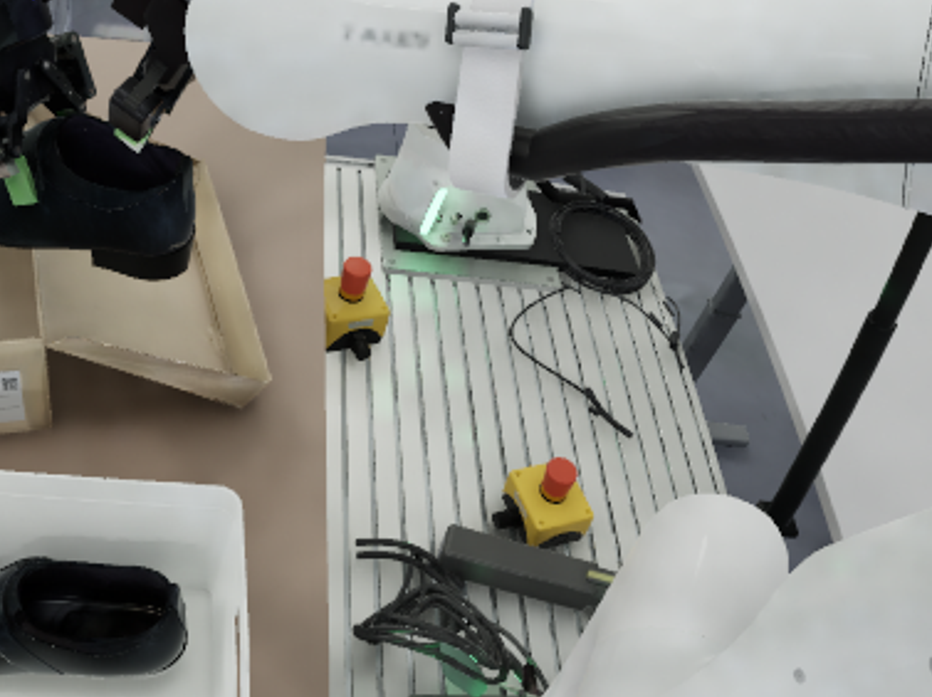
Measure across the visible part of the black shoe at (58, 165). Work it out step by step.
Real span ≈ 10.9 cm
Edges: (39, 249), (71, 113)
Span in the image = √((71 - 39)² + (249 - 113)²) = 140 px
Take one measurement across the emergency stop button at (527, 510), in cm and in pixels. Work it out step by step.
Real span ≈ 10.0 cm
Edges: (492, 521), (582, 494)
Span in the image = √((582 - 492)² + (521 - 494)²) = 94 px
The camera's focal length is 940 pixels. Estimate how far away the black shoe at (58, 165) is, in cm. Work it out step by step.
Depth = focal length · real span / span in the image = 940 · 10.9 / 140 = 73.2 cm
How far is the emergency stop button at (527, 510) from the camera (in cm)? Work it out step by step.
Depth = focal length · real span / span in the image = 940 · 10.0 / 94 = 100.0 cm
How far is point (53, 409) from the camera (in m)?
0.84
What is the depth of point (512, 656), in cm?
84.8
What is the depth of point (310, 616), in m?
0.75
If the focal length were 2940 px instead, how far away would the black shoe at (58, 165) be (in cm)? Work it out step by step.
Depth = focal length · real span / span in the image = 2940 · 10.9 / 140 = 228.9 cm
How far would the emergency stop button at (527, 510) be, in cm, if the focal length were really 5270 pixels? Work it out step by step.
Depth = focal length · real span / span in the image = 5270 · 10.0 / 94 = 560.6 cm
